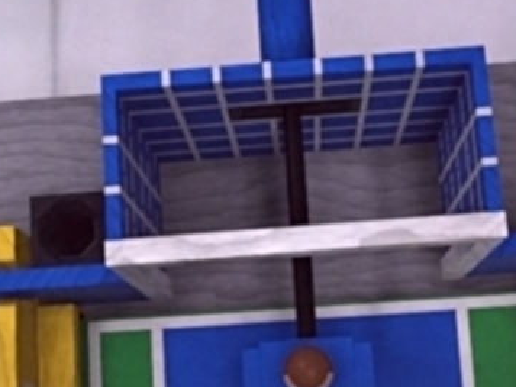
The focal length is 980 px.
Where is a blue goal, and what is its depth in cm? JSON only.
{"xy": [80, 247], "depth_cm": 29.0}
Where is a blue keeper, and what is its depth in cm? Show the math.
Position in the image: (335, 364)
Opposite edges: (242, 380), (373, 372)
Span in the image = √((373 - 242)² + (380 - 372)²) = 131 px
Actual span ≈ 3.2 cm
Distance from the camera = focal length × actual span / span in the image = 980 × 3.2 / 131 = 23.9 cm
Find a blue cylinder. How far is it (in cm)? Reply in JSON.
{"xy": [274, 23], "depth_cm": 25.4}
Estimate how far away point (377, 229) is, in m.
0.224
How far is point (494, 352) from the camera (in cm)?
27.6
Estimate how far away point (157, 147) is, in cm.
28.0
